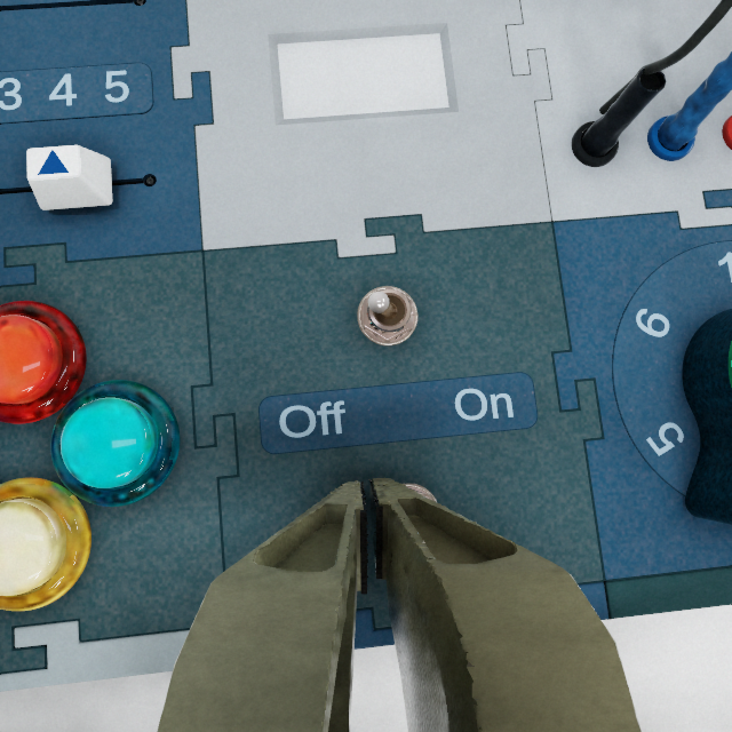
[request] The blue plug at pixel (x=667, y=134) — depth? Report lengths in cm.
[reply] The depth is 16.1 cm.
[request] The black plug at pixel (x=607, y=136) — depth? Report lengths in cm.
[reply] The depth is 15.5 cm.
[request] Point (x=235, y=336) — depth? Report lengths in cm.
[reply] The depth is 15.4 cm.
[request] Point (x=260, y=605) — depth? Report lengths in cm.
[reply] The depth is 7.9 cm.
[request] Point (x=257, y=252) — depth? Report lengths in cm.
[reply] The depth is 15.8 cm.
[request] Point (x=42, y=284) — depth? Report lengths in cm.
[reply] The depth is 15.4 cm.
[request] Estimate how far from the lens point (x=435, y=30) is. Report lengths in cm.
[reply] It's roughly 16.9 cm from the lens.
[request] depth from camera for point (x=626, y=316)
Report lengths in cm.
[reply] Roughly 15.9 cm.
